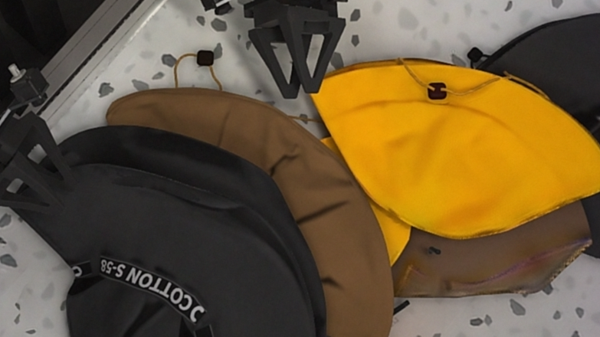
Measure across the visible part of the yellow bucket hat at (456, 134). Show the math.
Actual size ≈ 21.7 cm
Edges: (355, 177), (548, 97)
Apparent size = √((548 − 355)² + (177 − 97)²) = 209 px
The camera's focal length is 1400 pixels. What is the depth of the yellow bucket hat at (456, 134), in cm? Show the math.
Distance = focal length × actual size / apparent size = 1400 × 21.7 / 209 = 145.4 cm
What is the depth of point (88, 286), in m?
1.491
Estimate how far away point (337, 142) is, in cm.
147.8
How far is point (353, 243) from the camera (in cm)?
145.3
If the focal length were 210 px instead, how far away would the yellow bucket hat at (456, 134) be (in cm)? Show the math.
Distance = focal length × actual size / apparent size = 210 × 21.7 / 209 = 21.8 cm
